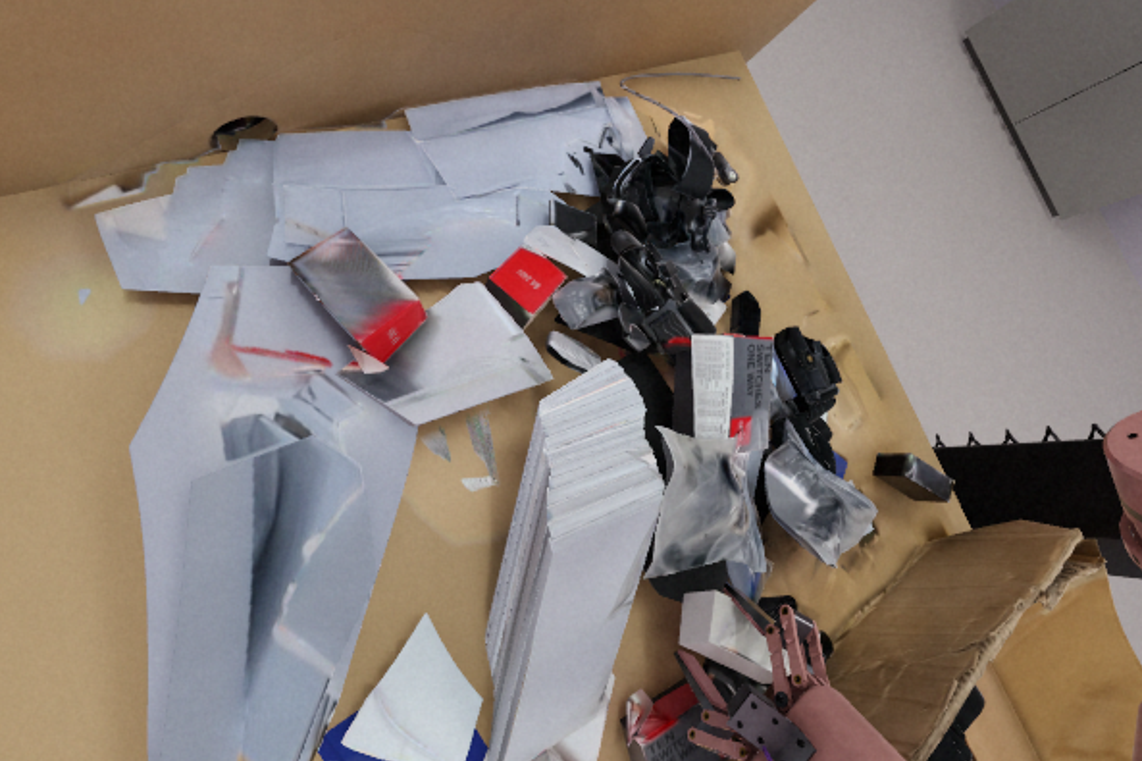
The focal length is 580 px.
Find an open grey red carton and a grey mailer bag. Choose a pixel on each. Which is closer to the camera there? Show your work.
Open grey red carton: at (725, 397), depth ≈ 46.5 cm
Grey mailer bag: at (272, 559), depth ≈ 40.8 cm
Comparison: 40.8 < 46.5
Answer: grey mailer bag
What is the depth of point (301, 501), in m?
0.419
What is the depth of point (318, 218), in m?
0.484
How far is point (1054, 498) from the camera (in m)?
0.767
